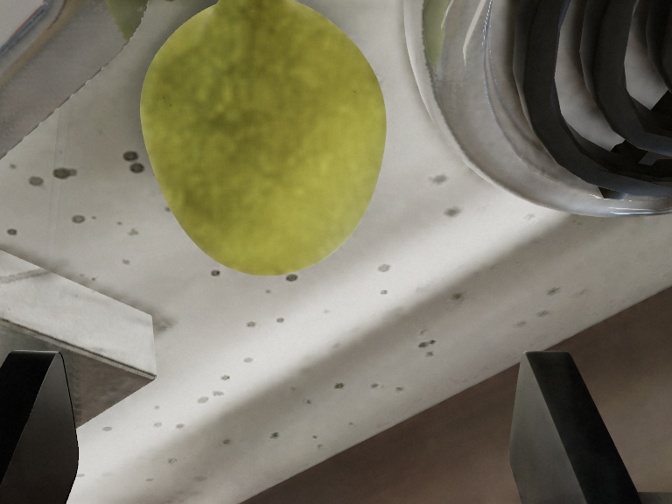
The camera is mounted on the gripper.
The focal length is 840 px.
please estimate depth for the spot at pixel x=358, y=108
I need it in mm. 123 mm
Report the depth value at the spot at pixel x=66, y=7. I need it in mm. 131 mm
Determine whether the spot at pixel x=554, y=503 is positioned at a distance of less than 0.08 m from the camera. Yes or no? No
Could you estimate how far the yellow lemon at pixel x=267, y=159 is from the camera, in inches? 4.6 in
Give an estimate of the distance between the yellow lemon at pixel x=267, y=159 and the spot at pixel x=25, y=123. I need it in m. 0.057 m
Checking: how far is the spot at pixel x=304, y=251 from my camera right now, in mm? 133 mm
